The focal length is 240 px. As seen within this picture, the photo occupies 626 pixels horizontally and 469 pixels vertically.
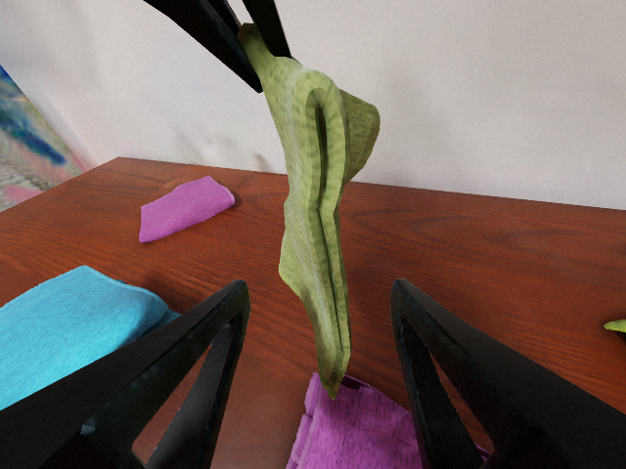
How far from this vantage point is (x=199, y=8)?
2.42 inches

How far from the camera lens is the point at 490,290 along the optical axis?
10.10 inches

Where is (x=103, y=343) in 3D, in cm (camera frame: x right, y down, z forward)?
(-17.4, 9.1, 20.6)

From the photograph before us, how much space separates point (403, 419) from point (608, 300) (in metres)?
0.26

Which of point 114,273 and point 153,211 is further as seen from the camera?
point 153,211

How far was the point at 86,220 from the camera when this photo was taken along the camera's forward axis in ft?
1.52

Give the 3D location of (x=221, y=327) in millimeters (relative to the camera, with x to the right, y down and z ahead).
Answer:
(-28, 28, 74)

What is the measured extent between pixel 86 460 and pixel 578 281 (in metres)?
0.39

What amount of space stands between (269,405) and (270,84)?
0.764 ft

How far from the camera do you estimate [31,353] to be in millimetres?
203

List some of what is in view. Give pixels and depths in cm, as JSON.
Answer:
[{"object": "folded green cloth", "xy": [326, 149], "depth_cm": 5.8}, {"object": "purple cloth", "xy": [187, 213], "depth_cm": 40.9}]

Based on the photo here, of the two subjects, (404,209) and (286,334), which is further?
(404,209)

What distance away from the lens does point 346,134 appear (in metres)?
0.05

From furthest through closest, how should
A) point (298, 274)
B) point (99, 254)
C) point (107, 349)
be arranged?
point (99, 254) → point (107, 349) → point (298, 274)

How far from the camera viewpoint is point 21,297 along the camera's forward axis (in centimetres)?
23.4

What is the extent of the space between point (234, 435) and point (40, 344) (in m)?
0.18

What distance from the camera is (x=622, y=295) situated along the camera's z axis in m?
0.23

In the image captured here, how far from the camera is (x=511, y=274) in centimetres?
26.8
